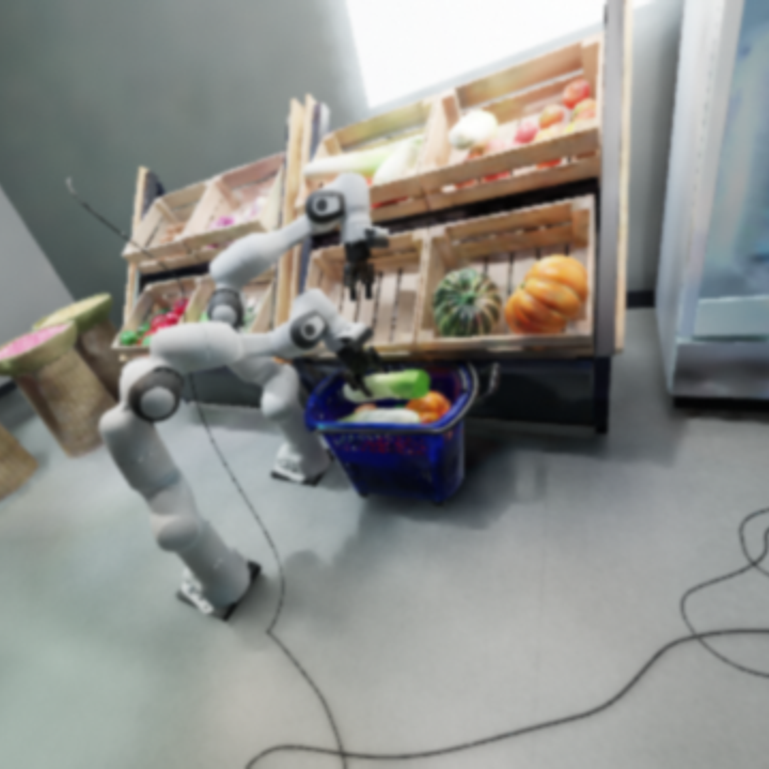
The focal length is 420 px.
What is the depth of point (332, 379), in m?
1.349
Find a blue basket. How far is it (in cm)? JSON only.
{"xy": [387, 468], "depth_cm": 119.6}
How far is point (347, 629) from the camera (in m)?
1.021
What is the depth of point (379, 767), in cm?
78.5
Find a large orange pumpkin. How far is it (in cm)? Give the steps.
Position in the image: (558, 287)
Endpoints: (523, 281), (574, 315)
Span in the image = √((574 - 523)² + (315 - 281)²) = 61 px
Physical span ≈ 13.8 cm
Depth = focal length · physical span / span in the image = 420 · 13.8 / 61 = 95.0 cm
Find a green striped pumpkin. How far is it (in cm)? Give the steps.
Position in the image: (462, 315)
Endpoints: (434, 303), (501, 303)
Span in the image = 501 - 434 = 67 px
Physical span ≈ 17.7 cm
Depth = focal length · physical span / span in the image = 420 · 17.7 / 67 = 111.0 cm
